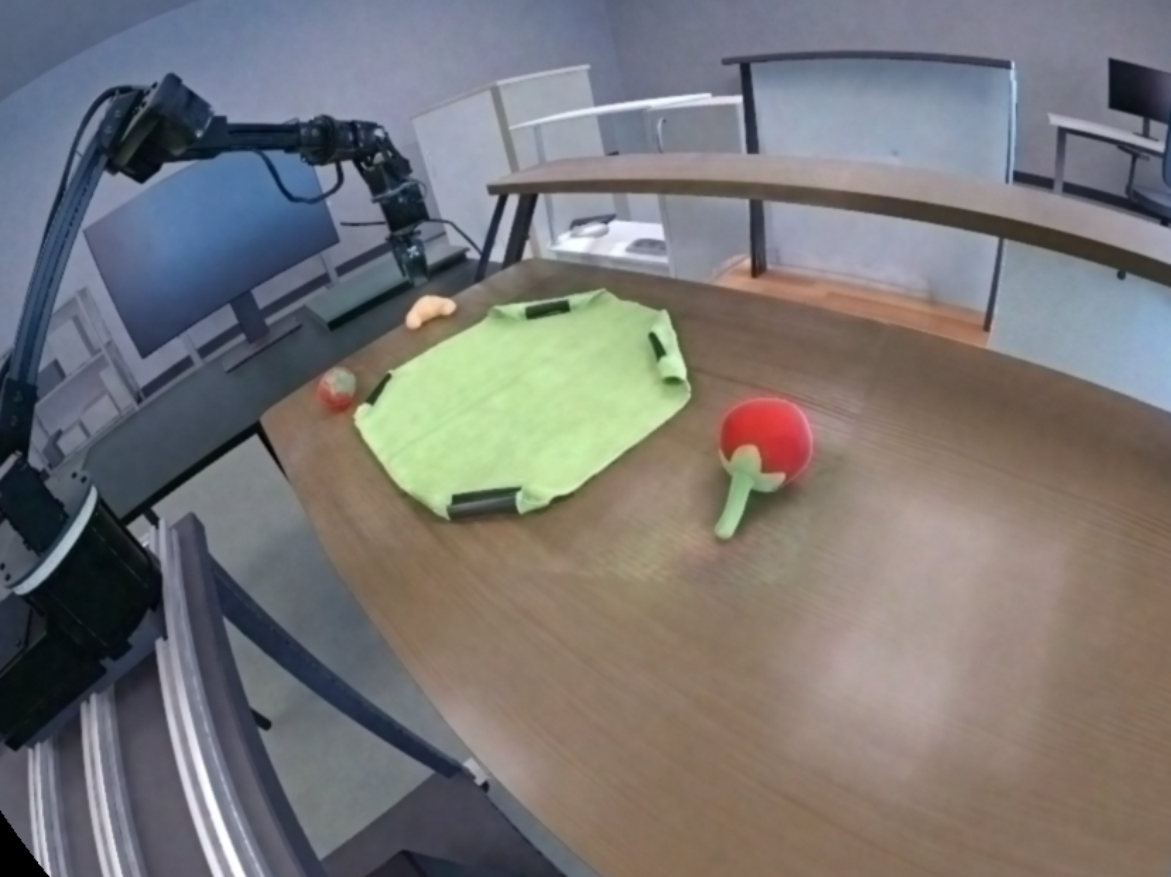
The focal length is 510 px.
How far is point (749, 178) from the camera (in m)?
0.383
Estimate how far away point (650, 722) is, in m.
0.188
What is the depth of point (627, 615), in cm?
23.6
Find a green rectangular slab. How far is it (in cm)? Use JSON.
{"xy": [384, 274], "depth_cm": 106.5}
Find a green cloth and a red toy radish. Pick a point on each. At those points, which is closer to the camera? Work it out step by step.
Green cloth: at (510, 404), depth: about 40.5 cm
Red toy radish: at (762, 461), depth: about 25.6 cm
Depths: 25.6 < 40.5
Answer: red toy radish
